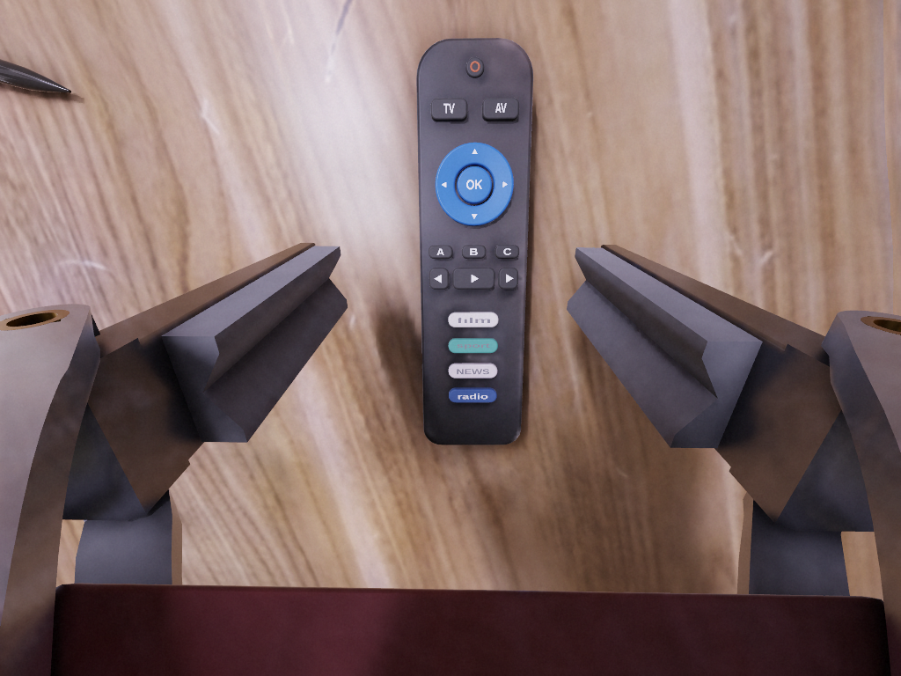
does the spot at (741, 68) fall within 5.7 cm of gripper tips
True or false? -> False.
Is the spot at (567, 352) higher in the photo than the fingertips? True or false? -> False.
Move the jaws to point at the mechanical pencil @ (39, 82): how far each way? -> Left: 14.9 cm and up: 5.7 cm.
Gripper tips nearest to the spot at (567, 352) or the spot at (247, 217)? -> The spot at (567, 352).
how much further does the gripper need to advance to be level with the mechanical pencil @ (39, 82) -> About 3.8 cm.
